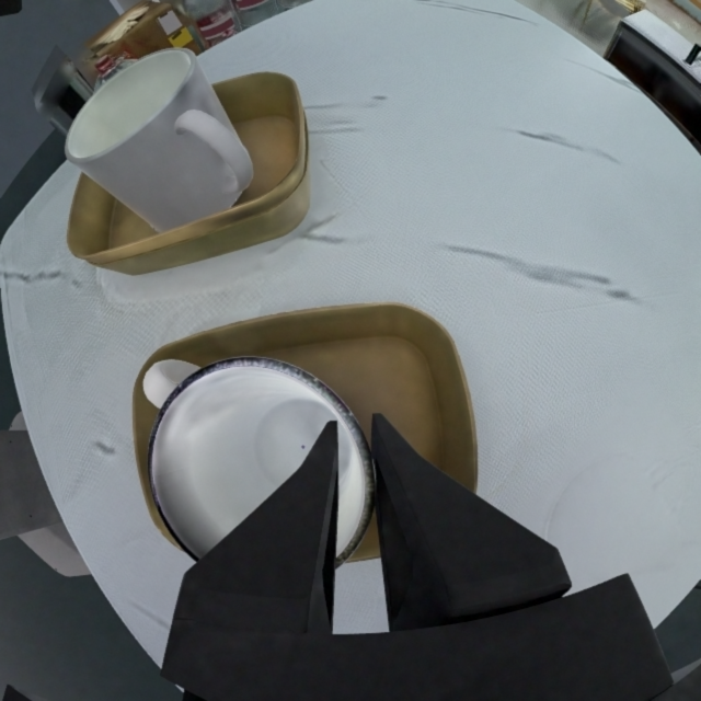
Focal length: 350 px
[request] What is the depth value of the white mug located at [140, 117]? [cm]
[reply] 16.4
[request] depth of the gold container located at [225, 239]
[cm]
[reply] 18.5
[request] Could you check which is nearer to the camera, the spot at pixel [204, 185] or the spot at pixel [254, 242]?
[reply] spot at pixel [204, 185]
